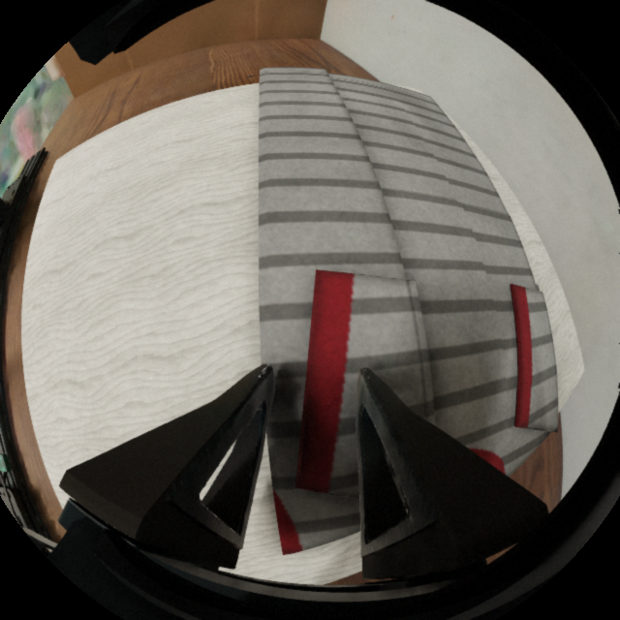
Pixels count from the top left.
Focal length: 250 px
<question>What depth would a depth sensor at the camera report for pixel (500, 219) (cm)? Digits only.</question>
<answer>15.9</answer>
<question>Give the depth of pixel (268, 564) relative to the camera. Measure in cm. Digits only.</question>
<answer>8.2</answer>
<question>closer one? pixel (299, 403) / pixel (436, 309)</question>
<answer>pixel (299, 403)</answer>
